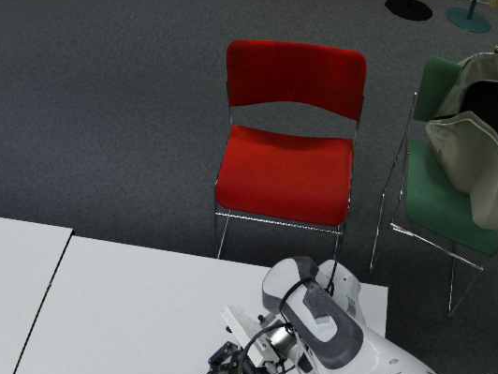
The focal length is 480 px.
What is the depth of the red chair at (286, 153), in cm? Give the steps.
Actual size ≈ 44.6 cm
Endpoints: (225, 148), (353, 159)
Size in the image = √((353 − 225)² + (159 − 148)²) = 128 px
Distance from the camera = focal length × actual size / size in the image = 480 × 44.6 / 128 = 167.2 cm
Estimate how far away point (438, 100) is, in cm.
144.5
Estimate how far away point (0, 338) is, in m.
1.023
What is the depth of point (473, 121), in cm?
124.1
